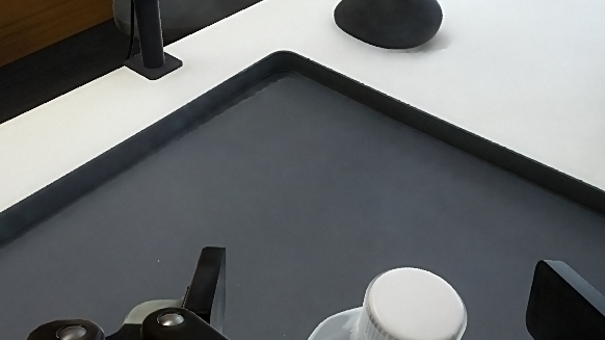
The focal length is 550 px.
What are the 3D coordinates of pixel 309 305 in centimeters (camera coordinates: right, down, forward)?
(0.4, 9.4, 38.4)

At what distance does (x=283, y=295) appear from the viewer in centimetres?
38.8

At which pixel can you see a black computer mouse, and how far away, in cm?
(389,8), 65.0 cm

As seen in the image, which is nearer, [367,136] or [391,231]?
[391,231]

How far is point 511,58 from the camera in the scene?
66.9 centimetres

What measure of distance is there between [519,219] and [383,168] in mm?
117

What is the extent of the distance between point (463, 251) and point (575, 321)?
301 mm

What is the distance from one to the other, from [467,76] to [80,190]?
0.427 metres

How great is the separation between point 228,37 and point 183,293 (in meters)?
0.381

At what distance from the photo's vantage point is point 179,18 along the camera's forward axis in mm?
1260

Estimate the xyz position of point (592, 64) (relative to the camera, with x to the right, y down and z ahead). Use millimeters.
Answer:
(327, -119, 667)

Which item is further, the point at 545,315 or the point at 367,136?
the point at 367,136

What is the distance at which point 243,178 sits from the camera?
479 mm

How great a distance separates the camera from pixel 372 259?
0.420 meters

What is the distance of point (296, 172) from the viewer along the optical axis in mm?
489

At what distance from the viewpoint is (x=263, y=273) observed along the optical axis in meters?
0.402

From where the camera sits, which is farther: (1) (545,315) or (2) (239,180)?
(2) (239,180)

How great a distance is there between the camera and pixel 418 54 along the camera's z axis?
66.5cm
